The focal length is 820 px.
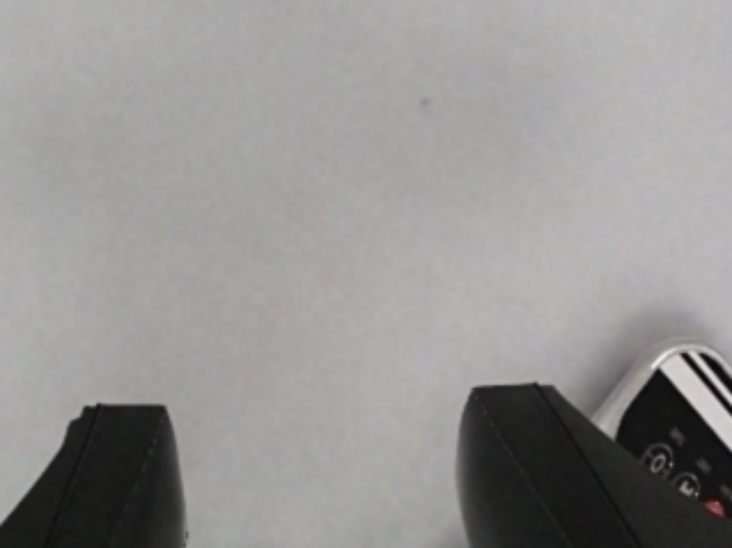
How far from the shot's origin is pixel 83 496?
0.312ft

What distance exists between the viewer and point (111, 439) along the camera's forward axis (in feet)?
0.352

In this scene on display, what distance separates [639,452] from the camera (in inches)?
8.70

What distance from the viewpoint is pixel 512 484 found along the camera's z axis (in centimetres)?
9.6

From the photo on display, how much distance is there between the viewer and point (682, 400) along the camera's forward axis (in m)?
0.225

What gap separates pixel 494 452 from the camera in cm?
10.3

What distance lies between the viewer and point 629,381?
22.3 cm
